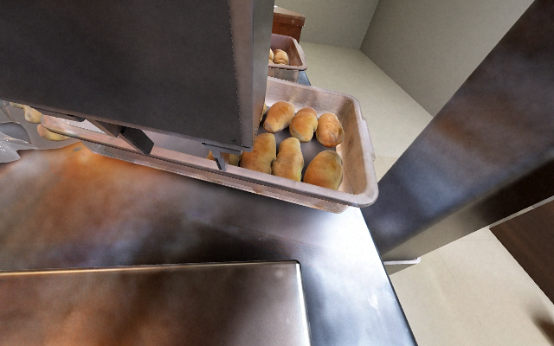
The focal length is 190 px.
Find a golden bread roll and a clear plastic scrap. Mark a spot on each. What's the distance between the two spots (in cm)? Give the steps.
Golden bread roll: at (279, 115), depth ≈ 42.9 cm
Clear plastic scrap: at (9, 156), depth ≈ 30.4 cm
Gap in the image plane ≈ 45.2 cm
Depth gap = 42.9 - 30.4 = 12.5 cm
Distance = √(gap in the image plane² + depth gap²) = √(45.2² + 12.5²) = 46.9 cm
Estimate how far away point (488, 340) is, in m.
1.012
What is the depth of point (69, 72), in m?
0.077
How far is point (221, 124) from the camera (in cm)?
9.4
